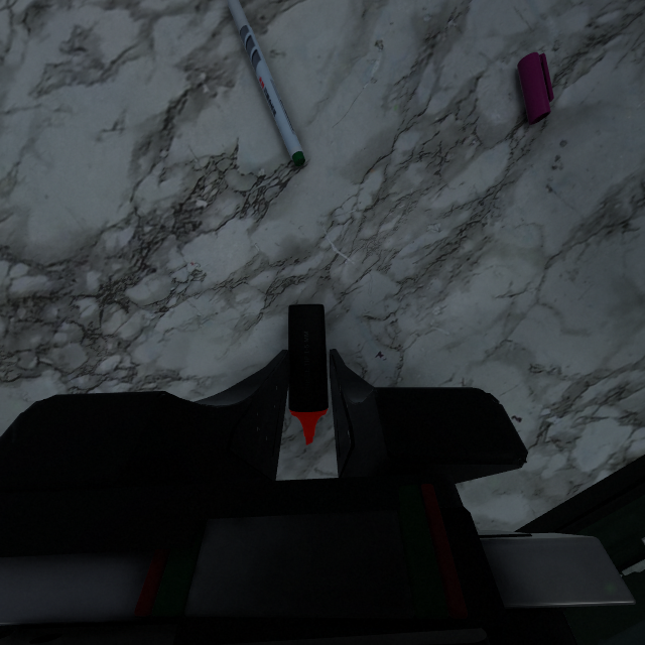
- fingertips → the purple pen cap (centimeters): 25.5
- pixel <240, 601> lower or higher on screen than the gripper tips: lower
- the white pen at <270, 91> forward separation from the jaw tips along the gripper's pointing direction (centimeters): 15.1
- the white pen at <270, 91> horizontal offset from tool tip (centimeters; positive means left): 2.4
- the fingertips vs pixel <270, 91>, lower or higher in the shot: lower
